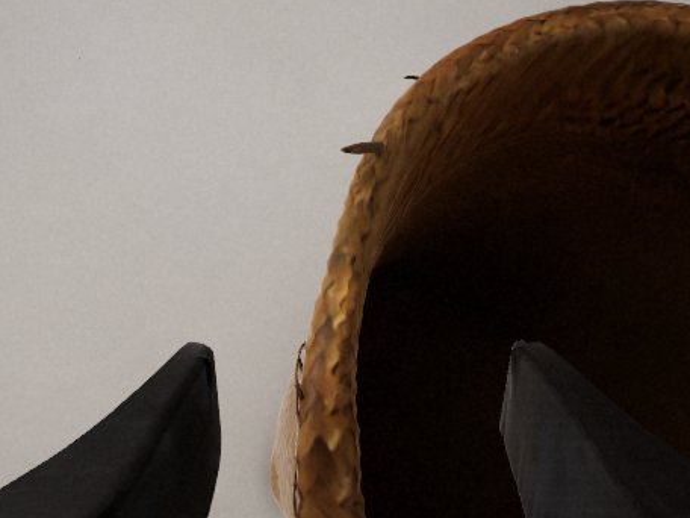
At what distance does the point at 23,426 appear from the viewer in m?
0.351

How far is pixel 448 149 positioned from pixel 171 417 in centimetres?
14.2

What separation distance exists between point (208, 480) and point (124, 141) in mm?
338

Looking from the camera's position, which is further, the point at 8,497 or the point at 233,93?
the point at 233,93

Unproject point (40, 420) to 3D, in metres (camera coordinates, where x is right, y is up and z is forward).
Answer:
(-0.167, -0.088, 0.354)

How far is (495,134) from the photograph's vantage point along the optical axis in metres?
0.227

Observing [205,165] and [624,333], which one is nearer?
[624,333]

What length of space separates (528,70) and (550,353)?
0.114 m

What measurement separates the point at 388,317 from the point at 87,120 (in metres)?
0.225

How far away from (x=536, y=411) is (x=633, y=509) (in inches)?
1.27

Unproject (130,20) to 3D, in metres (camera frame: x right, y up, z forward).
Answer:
(-0.143, 0.159, 0.429)

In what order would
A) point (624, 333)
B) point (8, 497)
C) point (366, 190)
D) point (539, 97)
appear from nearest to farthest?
1. point (8, 497)
2. point (366, 190)
3. point (539, 97)
4. point (624, 333)

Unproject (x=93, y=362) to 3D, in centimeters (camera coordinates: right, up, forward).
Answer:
(-14.3, -5.9, 36.7)

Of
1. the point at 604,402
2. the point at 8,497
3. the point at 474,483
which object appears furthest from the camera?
the point at 474,483

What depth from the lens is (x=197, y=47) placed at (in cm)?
43.3

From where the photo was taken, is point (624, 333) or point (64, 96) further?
point (64, 96)

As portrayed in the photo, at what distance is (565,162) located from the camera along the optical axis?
0.273m

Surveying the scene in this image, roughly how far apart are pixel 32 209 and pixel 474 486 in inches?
12.15

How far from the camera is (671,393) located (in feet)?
1.115

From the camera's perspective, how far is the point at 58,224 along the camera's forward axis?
0.384 metres

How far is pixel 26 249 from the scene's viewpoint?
14.83 inches

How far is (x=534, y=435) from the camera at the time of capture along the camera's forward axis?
10.3 centimetres

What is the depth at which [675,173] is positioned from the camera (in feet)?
0.846
